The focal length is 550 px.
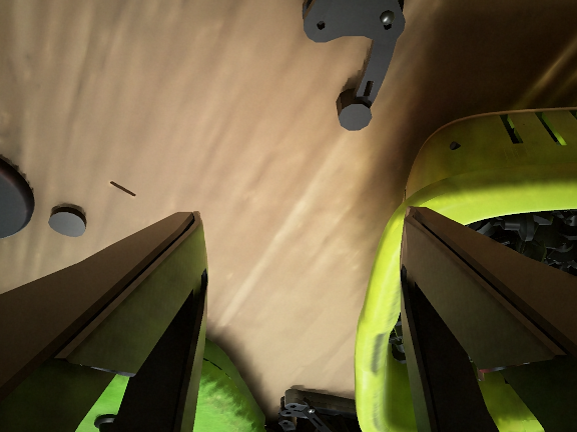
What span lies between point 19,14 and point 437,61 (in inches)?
4.99

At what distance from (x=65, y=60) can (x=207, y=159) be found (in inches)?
2.24

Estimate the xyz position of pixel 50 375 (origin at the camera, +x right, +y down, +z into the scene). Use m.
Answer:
(-0.019, 0.013, 0.045)

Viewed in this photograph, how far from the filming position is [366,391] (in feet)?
0.72

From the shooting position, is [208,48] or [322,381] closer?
[208,48]

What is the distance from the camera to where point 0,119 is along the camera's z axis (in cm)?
18.8

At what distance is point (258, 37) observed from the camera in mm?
169

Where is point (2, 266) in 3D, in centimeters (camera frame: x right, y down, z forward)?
(-12.5, 2.2, 24.5)

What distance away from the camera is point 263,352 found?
0.31m

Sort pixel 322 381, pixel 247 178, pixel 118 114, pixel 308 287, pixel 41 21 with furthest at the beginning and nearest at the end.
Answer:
pixel 322 381
pixel 308 287
pixel 247 178
pixel 118 114
pixel 41 21

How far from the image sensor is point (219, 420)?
0.30 m

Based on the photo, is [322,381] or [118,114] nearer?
[118,114]

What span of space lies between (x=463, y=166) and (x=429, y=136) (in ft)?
0.13

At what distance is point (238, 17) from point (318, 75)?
0.103 feet

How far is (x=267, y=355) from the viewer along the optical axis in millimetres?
309

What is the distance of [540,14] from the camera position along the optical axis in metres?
0.17

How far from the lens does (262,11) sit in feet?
0.54
